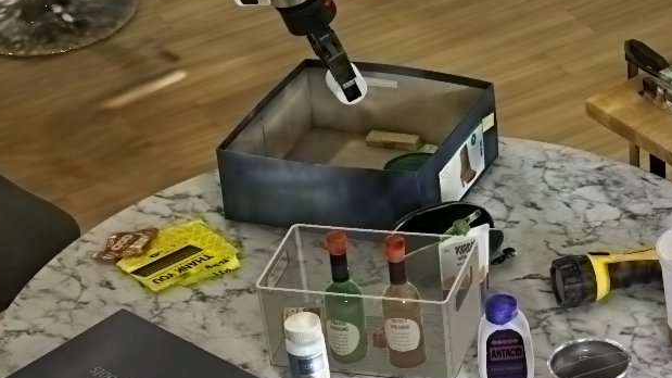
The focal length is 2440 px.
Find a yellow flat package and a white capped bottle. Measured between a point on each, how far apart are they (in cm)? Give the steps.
Yellow flat package: pixel (189, 256), depth ≈ 337.1 cm
White capped bottle: pixel (311, 362), depth ≈ 304.5 cm
Offset across the image ≈ 22.4 cm
Depth offset = 337.1 − 304.5 = 32.6 cm
Distance = √(offset across the image² + depth offset²) = √(22.4² + 32.6²) = 39.6 cm
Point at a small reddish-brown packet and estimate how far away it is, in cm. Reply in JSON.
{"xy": [117, 246], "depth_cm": 340.5}
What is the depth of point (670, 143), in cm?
339.8
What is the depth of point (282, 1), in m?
3.293
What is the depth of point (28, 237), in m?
3.960
